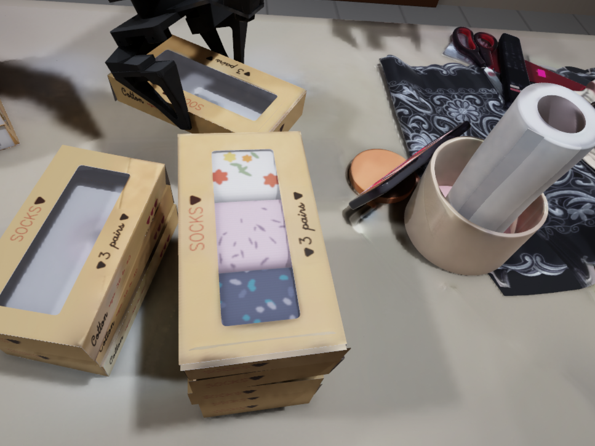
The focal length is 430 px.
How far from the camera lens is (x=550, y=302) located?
1.586 feet

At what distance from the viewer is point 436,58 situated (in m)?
0.739

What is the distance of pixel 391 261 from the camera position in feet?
1.617

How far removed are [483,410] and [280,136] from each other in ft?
1.058

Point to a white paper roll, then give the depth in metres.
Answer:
(499,173), 0.381 metres

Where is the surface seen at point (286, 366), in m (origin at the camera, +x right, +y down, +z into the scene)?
(-0.007, 0.091, 0.270)

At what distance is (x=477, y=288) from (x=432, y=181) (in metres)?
0.140

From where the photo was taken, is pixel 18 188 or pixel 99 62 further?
pixel 99 62

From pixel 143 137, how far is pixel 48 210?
224 millimetres

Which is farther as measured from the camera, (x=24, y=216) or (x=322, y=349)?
(x=24, y=216)

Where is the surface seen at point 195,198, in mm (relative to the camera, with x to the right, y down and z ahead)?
(-70, -17, 297)

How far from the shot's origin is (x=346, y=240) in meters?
0.502

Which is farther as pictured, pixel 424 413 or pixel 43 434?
pixel 424 413

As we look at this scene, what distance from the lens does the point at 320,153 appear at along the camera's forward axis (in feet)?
1.900

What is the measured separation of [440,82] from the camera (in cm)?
69.9

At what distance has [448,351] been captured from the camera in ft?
1.434

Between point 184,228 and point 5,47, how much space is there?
55.8 cm

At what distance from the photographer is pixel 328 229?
50.9cm
